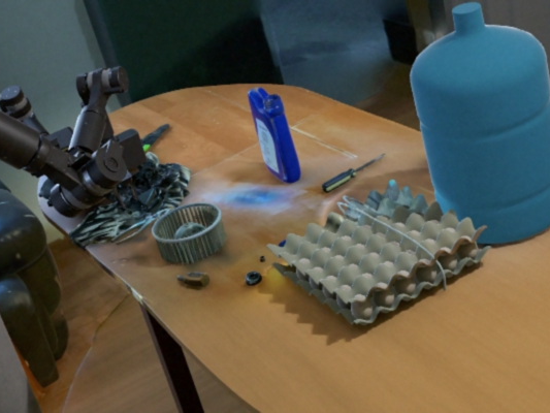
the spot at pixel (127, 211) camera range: 9 ft.
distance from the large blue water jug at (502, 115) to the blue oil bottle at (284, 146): 2 ft.
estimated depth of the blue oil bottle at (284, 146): 9 ft.
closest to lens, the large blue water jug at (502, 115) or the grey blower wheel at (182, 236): The large blue water jug.
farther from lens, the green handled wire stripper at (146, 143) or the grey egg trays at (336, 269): The green handled wire stripper.
